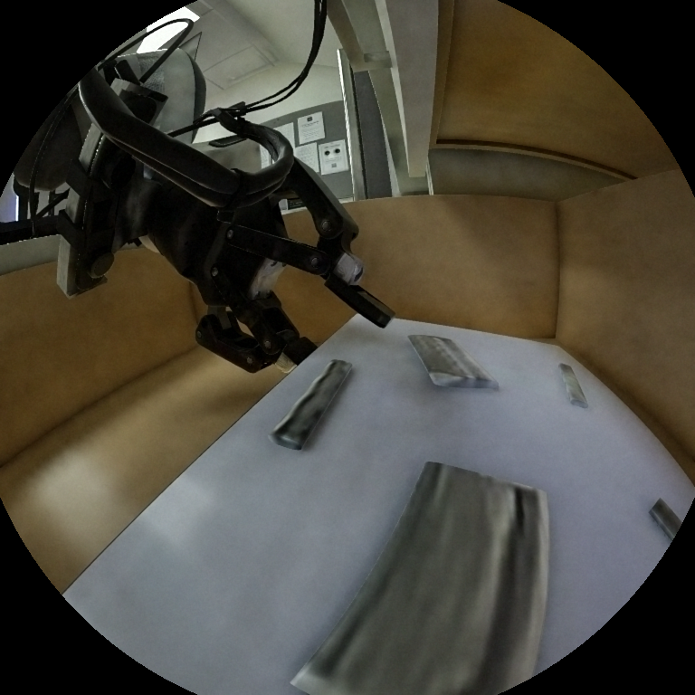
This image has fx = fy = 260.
1. Point (549, 407) — depth?
0.093m
2. Point (169, 193) — depth?
0.119m
3. Point (364, 111) — depth?
0.787m
4. Point (66, 331) — depth?
0.143m
5. Point (270, 132) — depth?
0.086m
